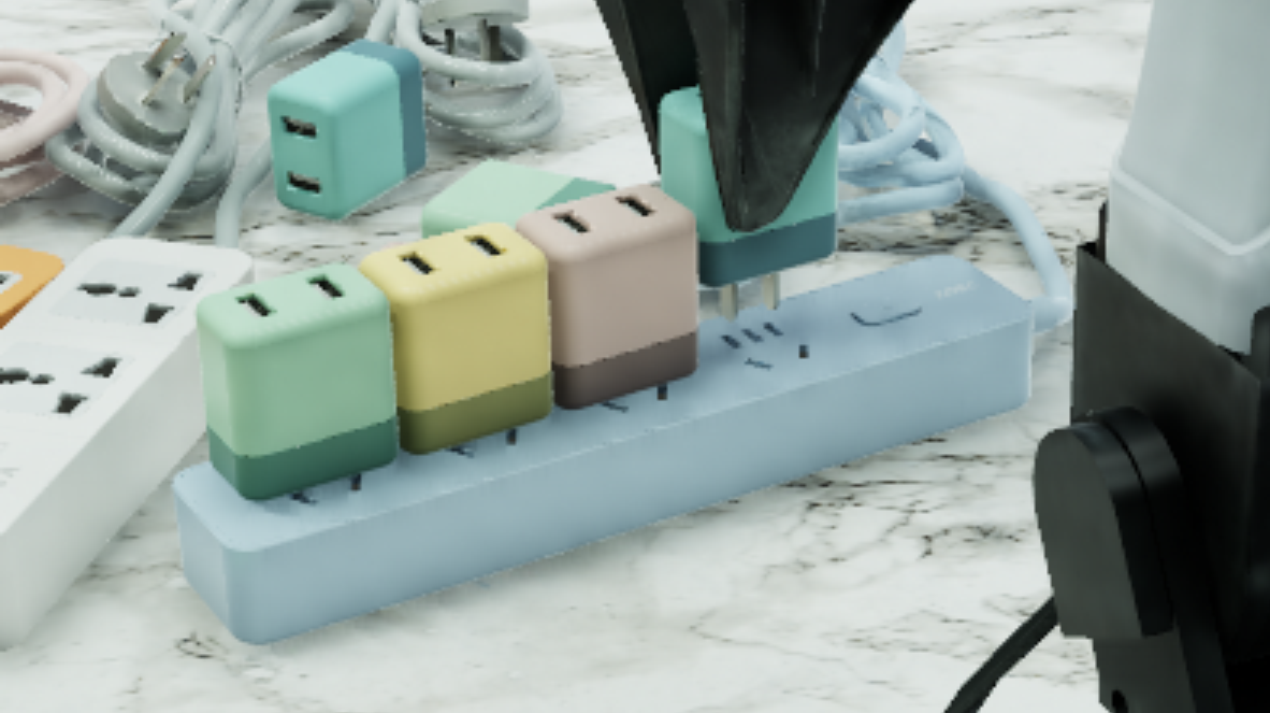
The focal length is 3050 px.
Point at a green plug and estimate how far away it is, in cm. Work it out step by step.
Pixel: (314, 327)
Endpoints: (288, 274), (310, 486)
Apparent size = sqrt((310 - 288)^2 + (486 - 274)^2) = 213 px
Physical size ≈ 5.0 cm
Distance = focal length * physical size / apparent size = 3050 * 5.0 / 213 = 71.6 cm
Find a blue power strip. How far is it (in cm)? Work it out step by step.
Pixel: (456, 517)
Endpoints: (184, 568), (1056, 320)
Apparent size = sqrt((1056 - 184)^2 + (568 - 320)^2) = 907 px
Physical size ≈ 23.9 cm
Distance = focal length * physical size / apparent size = 3050 * 23.9 / 907 = 80.4 cm
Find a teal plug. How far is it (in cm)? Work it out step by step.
Pixel: (369, 130)
Endpoints: (344, 48), (357, 209)
Apparent size = sqrt((357 - 344)^2 + (209 - 48)^2) = 162 px
Physical size ≈ 5.0 cm
Distance = focal length * physical size / apparent size = 3050 * 5.0 / 162 = 94.1 cm
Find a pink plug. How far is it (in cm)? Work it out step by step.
Pixel: (630, 288)
Endpoints: (599, 194), (641, 389)
Apparent size = sqrt((641 - 599)^2 + (389 - 194)^2) = 199 px
Physical size ≈ 5.0 cm
Distance = focal length * physical size / apparent size = 3050 * 5.0 / 199 = 76.6 cm
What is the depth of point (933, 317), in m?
0.805
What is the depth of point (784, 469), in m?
0.782
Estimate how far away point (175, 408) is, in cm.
78.8
